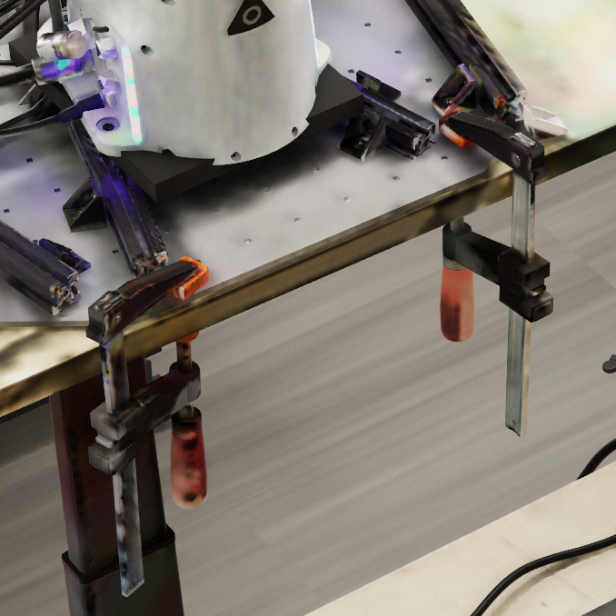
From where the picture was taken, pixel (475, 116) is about 2.67 m away.
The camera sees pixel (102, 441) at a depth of 2.56 m.
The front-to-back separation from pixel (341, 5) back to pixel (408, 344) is 1.11 m.
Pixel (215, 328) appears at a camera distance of 3.95 m.
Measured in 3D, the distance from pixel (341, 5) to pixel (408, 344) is 1.14 m.
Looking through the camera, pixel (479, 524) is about 3.71 m away.
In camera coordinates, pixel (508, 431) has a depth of 3.81 m.
